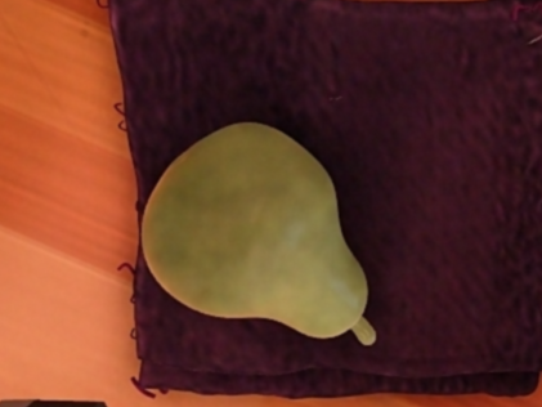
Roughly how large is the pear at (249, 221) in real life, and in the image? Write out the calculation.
True size ≈ 4.0 cm
Endpoints: (148, 201), (346, 242)
Size in pixels = √((346 − 148)² + (242 − 201)²) = 202 px
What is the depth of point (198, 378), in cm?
13.9
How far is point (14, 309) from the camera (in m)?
0.150
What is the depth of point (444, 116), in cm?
13.4
